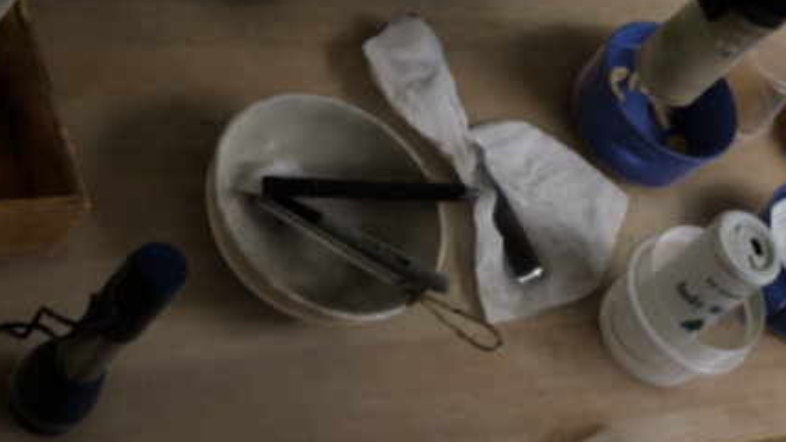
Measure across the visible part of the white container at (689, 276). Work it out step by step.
Physical span ≈ 4.6 cm
Opposite edges: (694, 238), (741, 301)
Span in pixels = √((741 − 694)² + (301 − 238)²) = 79 px
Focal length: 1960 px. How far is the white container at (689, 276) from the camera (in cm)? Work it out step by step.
Distance from the camera = focal length × physical span / span in pixels = 1960 × 4.6 / 79 = 114.1 cm
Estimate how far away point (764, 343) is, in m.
1.29
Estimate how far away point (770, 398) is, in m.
1.26
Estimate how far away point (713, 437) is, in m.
1.22
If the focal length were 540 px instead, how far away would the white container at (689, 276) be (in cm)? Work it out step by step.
Distance from the camera = focal length × physical span / span in pixels = 540 × 4.6 / 79 = 31.4 cm
